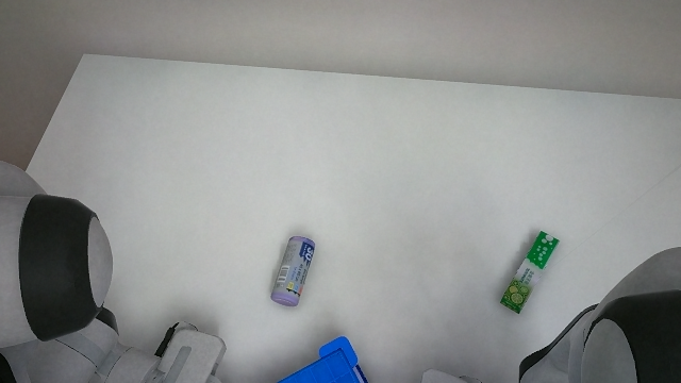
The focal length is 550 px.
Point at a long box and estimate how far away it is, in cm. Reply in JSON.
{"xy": [535, 255], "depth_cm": 91.5}
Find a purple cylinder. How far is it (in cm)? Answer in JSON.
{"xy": [293, 283], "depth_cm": 89.8}
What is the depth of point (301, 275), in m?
0.911
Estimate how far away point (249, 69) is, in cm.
118.9
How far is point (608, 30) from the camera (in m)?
0.964
